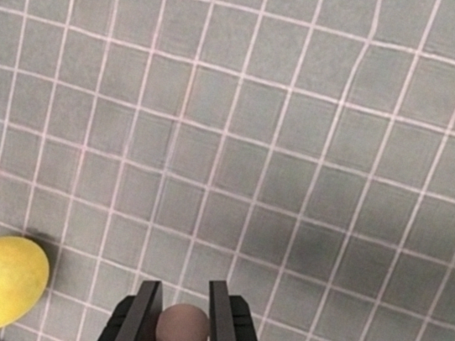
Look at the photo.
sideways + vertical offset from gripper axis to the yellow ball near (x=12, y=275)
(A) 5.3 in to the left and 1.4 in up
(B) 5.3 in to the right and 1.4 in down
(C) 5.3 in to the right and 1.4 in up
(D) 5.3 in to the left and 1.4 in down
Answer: D
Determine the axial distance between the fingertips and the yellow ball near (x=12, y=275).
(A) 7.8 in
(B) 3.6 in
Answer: B
